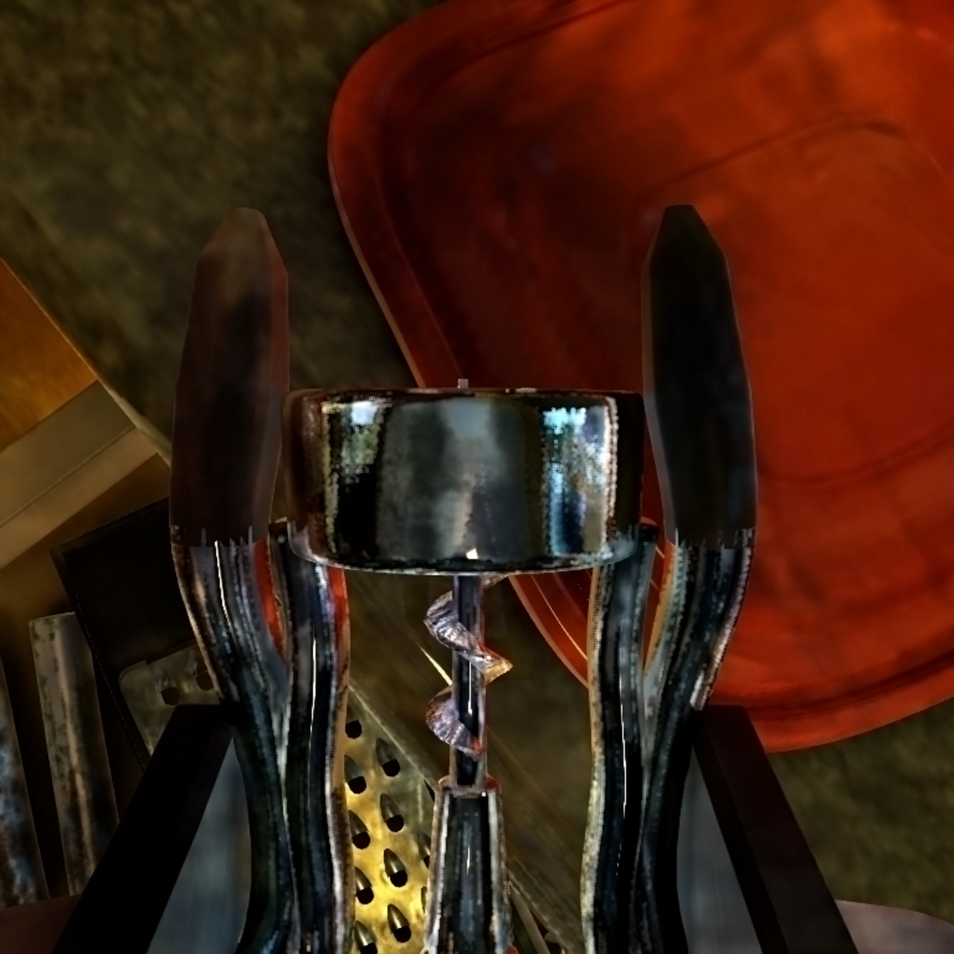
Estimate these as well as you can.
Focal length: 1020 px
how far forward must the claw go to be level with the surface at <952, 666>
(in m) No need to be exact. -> Approx. 0.08 meters.
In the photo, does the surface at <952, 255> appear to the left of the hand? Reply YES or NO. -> NO.
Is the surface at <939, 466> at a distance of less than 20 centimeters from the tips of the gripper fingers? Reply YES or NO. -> YES.
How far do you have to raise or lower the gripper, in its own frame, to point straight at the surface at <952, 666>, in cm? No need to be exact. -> It's 3 centimeters down in the gripper's frame.
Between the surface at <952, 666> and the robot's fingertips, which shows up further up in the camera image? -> In the camera image, the surface at <952, 666> appears further up.
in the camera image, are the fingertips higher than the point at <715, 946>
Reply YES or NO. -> YES.
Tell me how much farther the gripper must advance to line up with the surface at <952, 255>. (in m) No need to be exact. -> That'd be 0.11 meters.
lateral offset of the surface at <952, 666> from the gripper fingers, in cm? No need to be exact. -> Probably 9 centimeters to the right.
